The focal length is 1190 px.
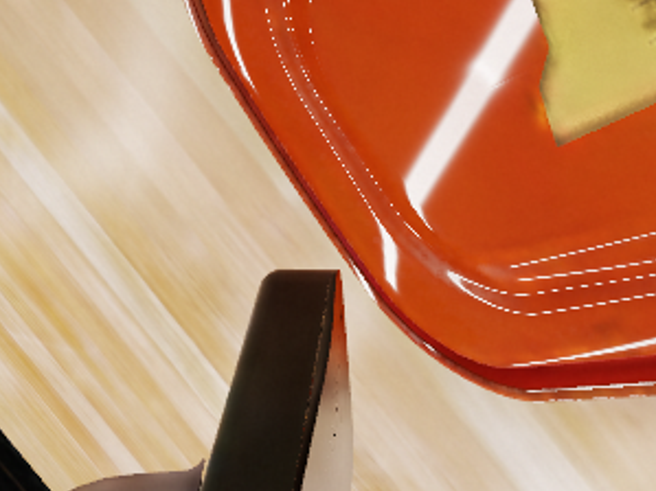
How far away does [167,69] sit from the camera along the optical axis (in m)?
0.283

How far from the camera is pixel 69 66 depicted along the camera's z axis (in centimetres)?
32.1

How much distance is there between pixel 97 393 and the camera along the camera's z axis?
1.541 ft

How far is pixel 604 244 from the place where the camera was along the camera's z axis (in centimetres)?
17.8

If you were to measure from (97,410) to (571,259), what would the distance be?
0.329 m

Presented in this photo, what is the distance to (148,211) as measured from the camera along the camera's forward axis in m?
0.338

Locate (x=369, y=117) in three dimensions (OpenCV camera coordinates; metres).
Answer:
(0.007, -0.022, 0.204)

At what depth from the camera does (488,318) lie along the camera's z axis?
21.3cm

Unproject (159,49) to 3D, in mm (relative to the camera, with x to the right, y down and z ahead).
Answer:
(-38, -45, 280)

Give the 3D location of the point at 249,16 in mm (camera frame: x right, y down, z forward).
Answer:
(-14, -41, 215)

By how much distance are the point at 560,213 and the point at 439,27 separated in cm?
3.4

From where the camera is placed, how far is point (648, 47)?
0.149m

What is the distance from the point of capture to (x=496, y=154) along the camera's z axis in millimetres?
184

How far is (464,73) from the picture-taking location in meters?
0.179
